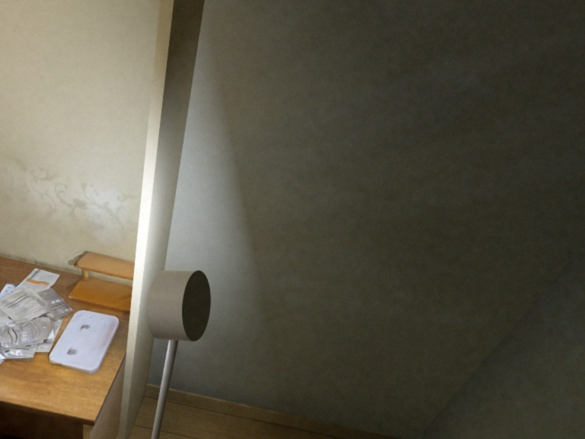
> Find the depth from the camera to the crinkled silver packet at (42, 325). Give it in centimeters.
Somewhere near 139 centimeters.
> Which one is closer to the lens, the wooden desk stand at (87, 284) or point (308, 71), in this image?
Point (308, 71) is closest.
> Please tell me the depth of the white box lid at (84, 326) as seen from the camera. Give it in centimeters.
It's about 144 centimeters away.
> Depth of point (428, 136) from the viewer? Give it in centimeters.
Estimated at 136 centimeters.
